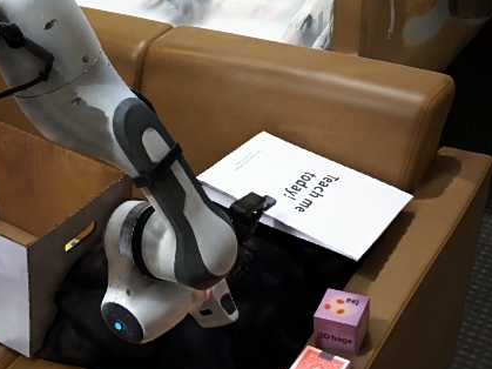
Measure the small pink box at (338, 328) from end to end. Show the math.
True span: about 8.3 cm
Opposite edges: (334, 348), (348, 292)
Apparent span = sqrt((348 - 334)^2 + (348 - 292)^2) = 58 px
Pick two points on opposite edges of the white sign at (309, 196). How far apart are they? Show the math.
True span: about 30.0 cm
Opposite edges: (222, 159), (384, 229)
Apparent span = sqrt((384 - 222)^2 + (229 - 159)^2) = 176 px
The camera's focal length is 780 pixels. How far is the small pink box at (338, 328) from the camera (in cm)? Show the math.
Depth = focal length * true span / apparent span = 780 * 8.3 / 58 = 111.6 cm
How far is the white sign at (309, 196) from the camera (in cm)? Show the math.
Depth = focal length * true span / apparent span = 780 * 30.0 / 176 = 133.0 cm
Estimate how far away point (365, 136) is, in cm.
135.9
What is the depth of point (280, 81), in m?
1.428
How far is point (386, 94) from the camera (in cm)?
133.7
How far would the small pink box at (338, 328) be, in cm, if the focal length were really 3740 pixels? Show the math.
Depth = focal length * true span / apparent span = 3740 * 8.3 / 58 = 535.2 cm
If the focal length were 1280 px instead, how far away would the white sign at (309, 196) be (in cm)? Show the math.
Depth = focal length * true span / apparent span = 1280 * 30.0 / 176 = 218.2 cm
